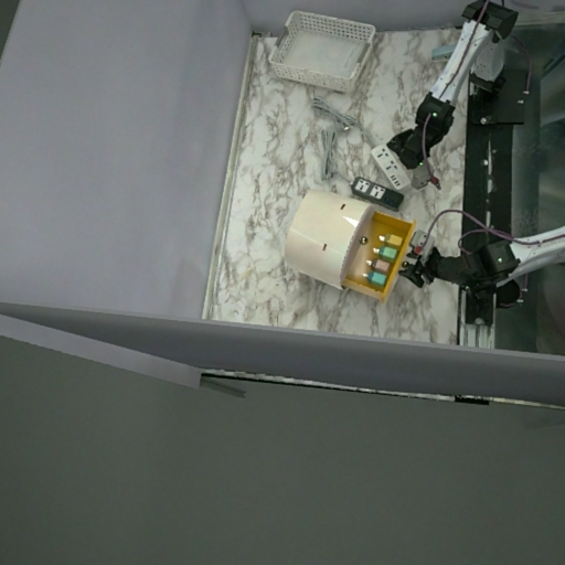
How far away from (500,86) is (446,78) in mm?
329

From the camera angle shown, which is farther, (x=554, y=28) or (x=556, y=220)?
(x=554, y=28)

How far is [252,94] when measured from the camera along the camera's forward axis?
1830 mm

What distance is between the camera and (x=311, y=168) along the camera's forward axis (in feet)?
5.584

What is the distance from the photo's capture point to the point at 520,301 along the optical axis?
1.436 meters

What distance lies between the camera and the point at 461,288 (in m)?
1.495

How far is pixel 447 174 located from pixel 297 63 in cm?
64.6

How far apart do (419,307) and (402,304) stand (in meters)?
0.049

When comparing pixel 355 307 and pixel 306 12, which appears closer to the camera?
pixel 355 307

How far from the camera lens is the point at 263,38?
74.32 inches

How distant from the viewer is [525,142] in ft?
5.174

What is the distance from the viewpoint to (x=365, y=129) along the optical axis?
1.701 m

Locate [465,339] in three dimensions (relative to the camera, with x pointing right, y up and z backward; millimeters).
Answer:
(495, -154, -1468)

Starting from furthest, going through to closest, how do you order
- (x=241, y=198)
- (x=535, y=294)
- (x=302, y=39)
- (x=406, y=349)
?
(x=302, y=39), (x=241, y=198), (x=535, y=294), (x=406, y=349)

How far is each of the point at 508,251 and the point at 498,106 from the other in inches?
24.37

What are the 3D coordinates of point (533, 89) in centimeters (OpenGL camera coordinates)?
(75.1, 57.6, -161.9)

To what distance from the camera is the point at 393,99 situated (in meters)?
1.711
